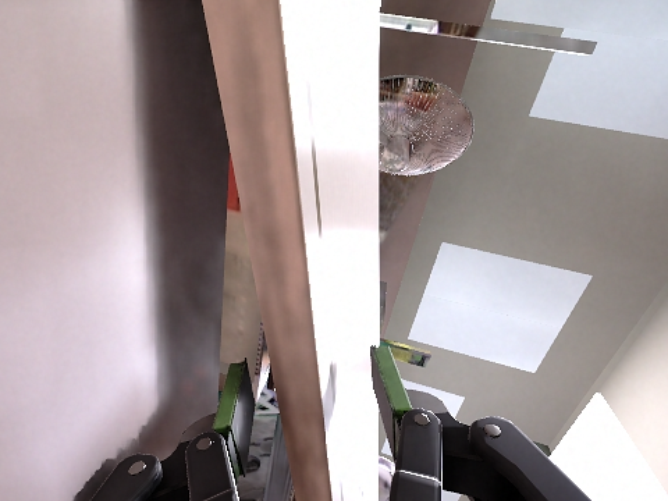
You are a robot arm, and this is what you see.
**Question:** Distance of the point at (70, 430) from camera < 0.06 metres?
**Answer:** no

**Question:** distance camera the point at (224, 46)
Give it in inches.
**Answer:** 3.1 inches

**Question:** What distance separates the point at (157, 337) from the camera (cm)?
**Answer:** 11.7 centimetres

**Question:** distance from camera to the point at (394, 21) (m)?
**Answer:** 1.557 metres

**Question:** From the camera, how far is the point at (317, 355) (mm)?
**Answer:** 119 millimetres

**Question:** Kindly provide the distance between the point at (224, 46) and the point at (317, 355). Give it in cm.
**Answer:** 9.4 centimetres

